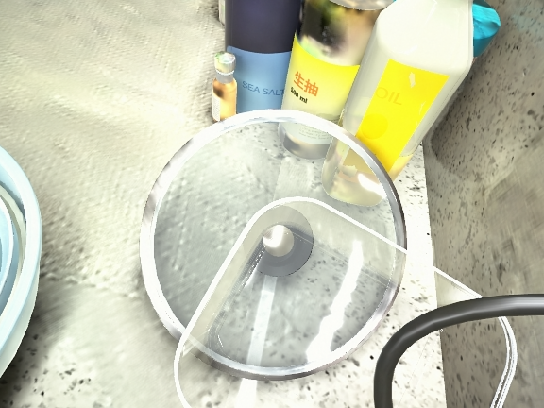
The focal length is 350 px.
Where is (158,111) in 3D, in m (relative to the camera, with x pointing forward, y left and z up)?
(0.375, 0.118, 0.097)

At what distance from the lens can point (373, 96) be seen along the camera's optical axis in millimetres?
236

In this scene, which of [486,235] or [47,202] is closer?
[486,235]

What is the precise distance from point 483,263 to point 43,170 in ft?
1.194

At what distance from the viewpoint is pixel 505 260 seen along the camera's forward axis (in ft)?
0.718

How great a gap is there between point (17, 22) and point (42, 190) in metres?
0.254

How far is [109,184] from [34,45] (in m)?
0.219

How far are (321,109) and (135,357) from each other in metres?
0.238

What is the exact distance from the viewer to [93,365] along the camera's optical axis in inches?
9.45

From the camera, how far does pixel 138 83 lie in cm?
39.5

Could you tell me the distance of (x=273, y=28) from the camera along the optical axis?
0.298m

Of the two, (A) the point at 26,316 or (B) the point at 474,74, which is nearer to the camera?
(A) the point at 26,316

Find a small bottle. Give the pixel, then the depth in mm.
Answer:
(229, 103), 347 mm

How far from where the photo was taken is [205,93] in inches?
15.75

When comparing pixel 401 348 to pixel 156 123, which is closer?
pixel 401 348

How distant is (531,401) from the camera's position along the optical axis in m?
0.177

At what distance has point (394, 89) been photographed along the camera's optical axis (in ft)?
0.739

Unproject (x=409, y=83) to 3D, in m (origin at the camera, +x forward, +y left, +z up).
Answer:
(0.219, -0.088, 0.077)
